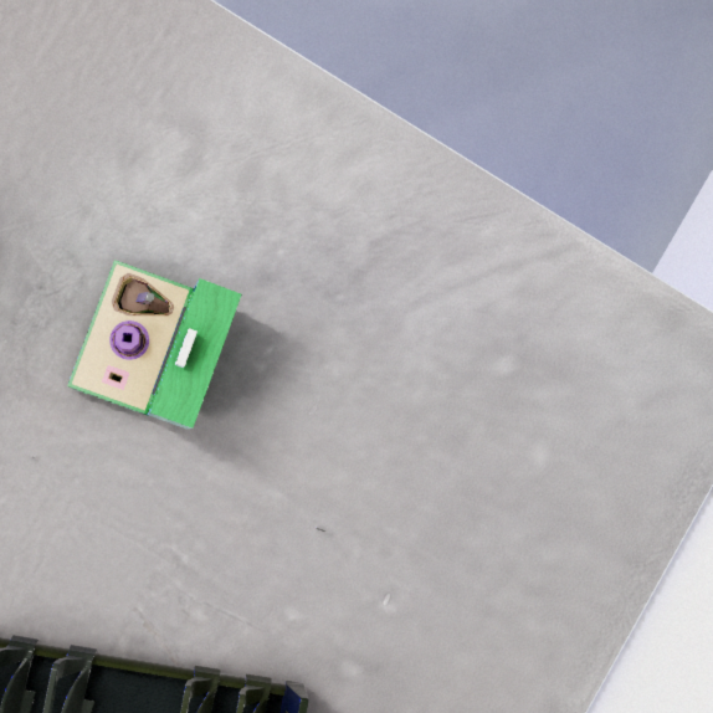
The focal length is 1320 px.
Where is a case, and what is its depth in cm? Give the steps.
Pixel: (169, 370)
Endpoints: (129, 409), (175, 282)
Size in pixels = sqrt((175 - 129)^2 + (409 - 282)^2) = 135 px
Physical size ≈ 11.7 cm
Distance from the camera = focal length * physical size / size in pixels = 1320 * 11.7 / 135 = 114.4 cm
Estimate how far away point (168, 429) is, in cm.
115.7
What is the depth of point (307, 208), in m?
1.18
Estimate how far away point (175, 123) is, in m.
1.18
